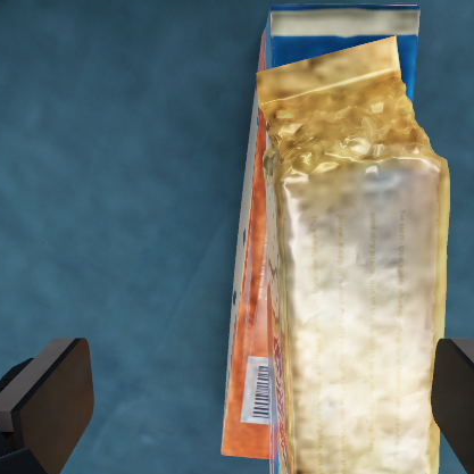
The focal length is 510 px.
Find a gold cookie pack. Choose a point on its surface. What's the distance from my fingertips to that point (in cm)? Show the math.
Where the fingertips would meet: pixel (262, 363), depth ≈ 13.4 cm
Gold cookie pack: pixel (333, 198), depth ≈ 15.6 cm
Ahead = object depth - fingertip depth = 15.6 - 13.4 = 2.2 cm
Right of the fingertips ≈ 2.2 cm
Down from the fingertips ≈ -4.7 cm
Total distance = sqrt(ahead^2 + right^2 + down^2) = sqrt(2.2^2 + 2.2^2 + (-4.7)^2) = 5.6 cm
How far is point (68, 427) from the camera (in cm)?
11.3
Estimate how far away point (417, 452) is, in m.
0.18
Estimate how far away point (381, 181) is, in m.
0.15
